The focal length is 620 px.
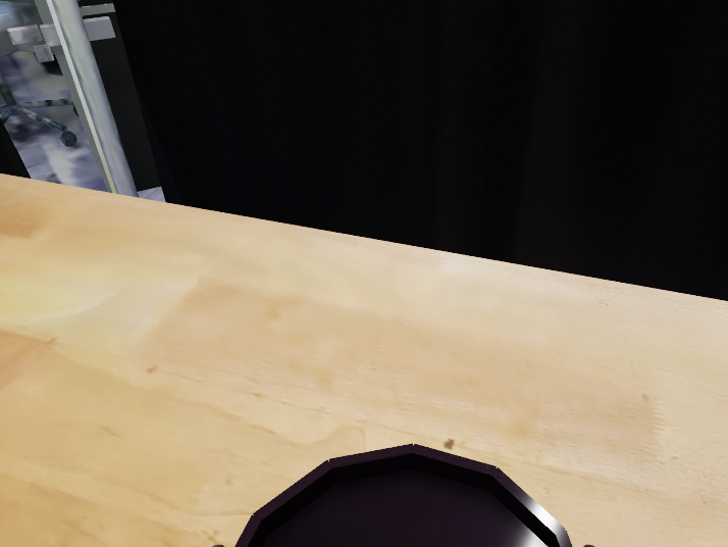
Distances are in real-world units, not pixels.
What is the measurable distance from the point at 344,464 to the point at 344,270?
28.3 centimetres

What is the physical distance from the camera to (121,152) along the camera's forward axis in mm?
920

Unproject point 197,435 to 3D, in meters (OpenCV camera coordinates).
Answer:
(-0.076, 0.076, 0.291)

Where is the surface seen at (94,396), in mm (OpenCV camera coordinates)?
(-132, 63, 317)

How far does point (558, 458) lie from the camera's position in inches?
10.36

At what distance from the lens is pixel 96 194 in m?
0.485

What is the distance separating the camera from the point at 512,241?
2.223ft

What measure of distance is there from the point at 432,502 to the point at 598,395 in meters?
0.212

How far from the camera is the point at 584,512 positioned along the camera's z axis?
240mm

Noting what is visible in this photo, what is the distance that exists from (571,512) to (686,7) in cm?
41.0

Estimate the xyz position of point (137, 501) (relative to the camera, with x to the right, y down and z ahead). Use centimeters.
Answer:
(-9.5, 9.7, 26.4)

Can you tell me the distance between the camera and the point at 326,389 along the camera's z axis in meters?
0.309

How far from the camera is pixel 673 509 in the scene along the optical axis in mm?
237

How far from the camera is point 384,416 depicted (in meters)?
0.291

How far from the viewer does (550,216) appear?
635mm

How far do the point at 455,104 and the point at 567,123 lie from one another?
0.111m

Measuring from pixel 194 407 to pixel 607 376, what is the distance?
0.206 metres
